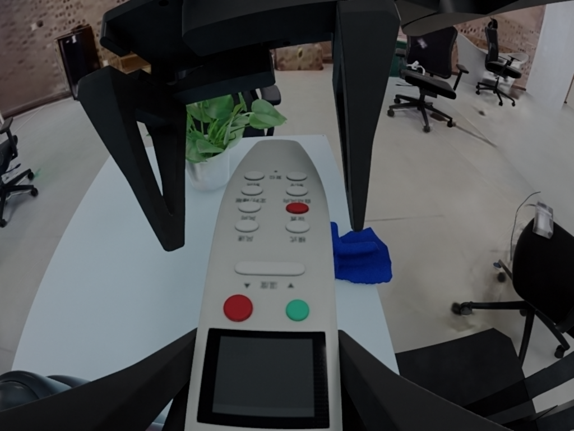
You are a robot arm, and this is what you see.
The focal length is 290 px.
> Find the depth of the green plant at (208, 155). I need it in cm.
About 52.6 centimetres
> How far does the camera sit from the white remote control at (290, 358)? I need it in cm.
About 6.7 centimetres
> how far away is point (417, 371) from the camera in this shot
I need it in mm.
About 735 millimetres
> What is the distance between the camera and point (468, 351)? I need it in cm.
About 76.0 centimetres
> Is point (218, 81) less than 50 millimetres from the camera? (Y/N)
N
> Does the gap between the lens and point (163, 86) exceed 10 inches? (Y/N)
N
